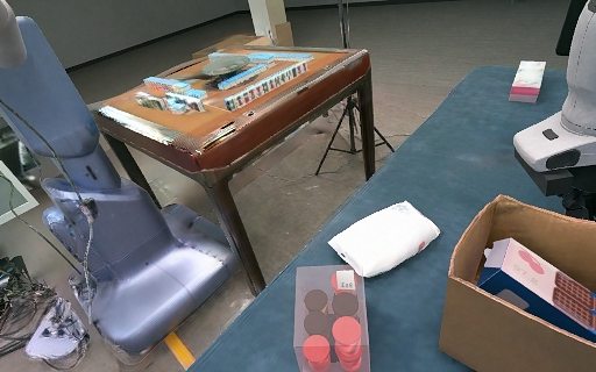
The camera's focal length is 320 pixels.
Guess how far the clear box located at <319, 302> is from the lens.
Answer:
38.6 centimeters
Tell me the distance from the camera to the white carton located at <533, 72>.
Answer:
87.1 centimeters
distance camera the spot at <302, 220>
Answer:
171.3 centimeters
Compute the depth of the spot at <572, 234> in camera coordinates.
Answer:
33.0 centimeters
Tell me how far into the scene the white soft package located at <373, 241> sits, measured from the camera.
Answer:
50.2 centimeters
what's the real distance the white soft package located at <373, 241> to the clear box located at <319, 302>
Answer:
15.8 centimeters
